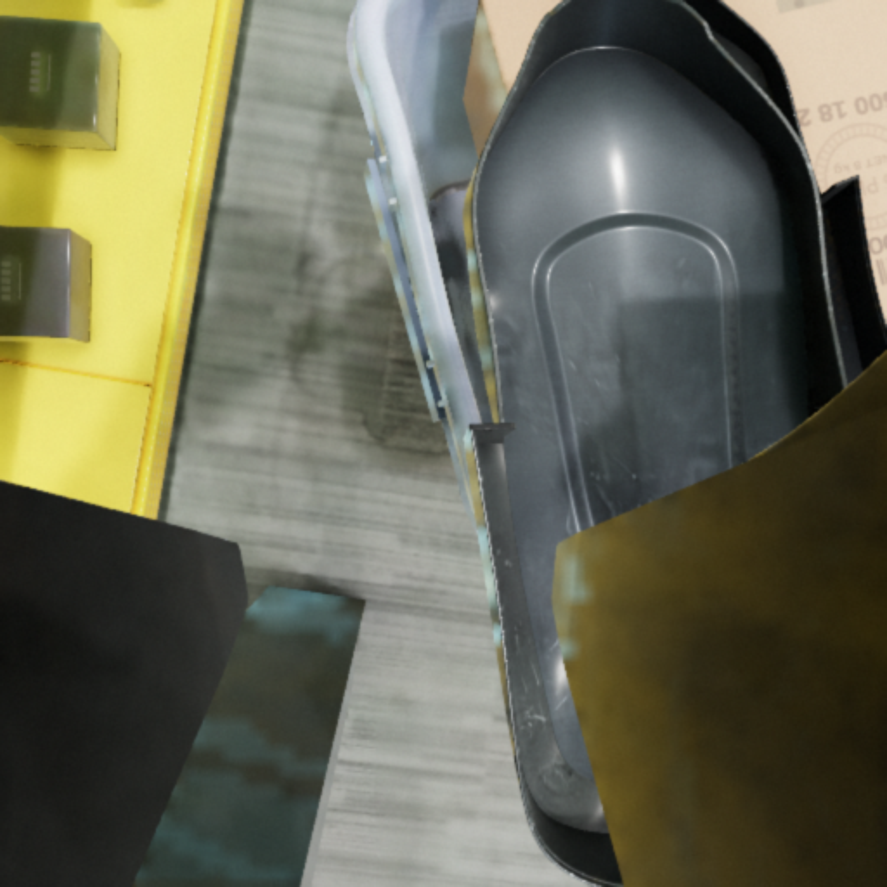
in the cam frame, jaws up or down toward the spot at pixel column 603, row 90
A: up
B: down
A
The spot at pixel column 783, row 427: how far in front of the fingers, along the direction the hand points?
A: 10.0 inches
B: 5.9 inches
B
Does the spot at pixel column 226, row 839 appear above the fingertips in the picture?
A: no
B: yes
A
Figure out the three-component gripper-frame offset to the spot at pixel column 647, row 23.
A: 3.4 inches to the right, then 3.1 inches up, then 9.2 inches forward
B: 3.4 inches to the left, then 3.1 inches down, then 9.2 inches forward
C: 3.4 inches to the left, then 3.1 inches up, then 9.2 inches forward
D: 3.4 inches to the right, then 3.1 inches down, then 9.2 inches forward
A
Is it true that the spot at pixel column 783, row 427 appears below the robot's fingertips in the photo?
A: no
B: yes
A
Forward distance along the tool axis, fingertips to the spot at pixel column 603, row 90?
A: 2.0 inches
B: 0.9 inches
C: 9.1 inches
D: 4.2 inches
C
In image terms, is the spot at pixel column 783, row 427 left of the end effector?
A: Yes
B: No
B
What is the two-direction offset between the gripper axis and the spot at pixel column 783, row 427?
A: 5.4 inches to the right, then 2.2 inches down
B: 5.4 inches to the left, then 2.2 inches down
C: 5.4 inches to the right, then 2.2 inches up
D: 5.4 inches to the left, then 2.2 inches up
A
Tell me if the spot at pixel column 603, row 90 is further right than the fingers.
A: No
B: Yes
B
